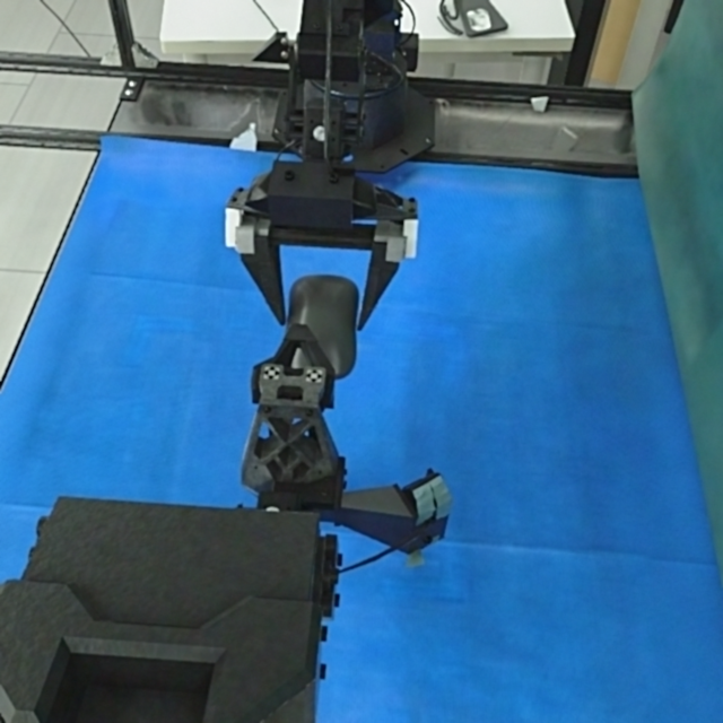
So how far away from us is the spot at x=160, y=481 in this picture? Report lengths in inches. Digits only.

31.9

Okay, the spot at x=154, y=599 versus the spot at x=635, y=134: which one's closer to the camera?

spot at x=154, y=599

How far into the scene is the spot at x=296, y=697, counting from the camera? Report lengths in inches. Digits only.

9.6

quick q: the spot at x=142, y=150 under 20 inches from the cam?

no

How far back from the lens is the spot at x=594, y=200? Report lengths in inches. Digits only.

42.4

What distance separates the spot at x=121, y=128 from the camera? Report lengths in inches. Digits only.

45.1

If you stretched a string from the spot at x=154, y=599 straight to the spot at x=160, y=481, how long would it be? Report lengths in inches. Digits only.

22.4

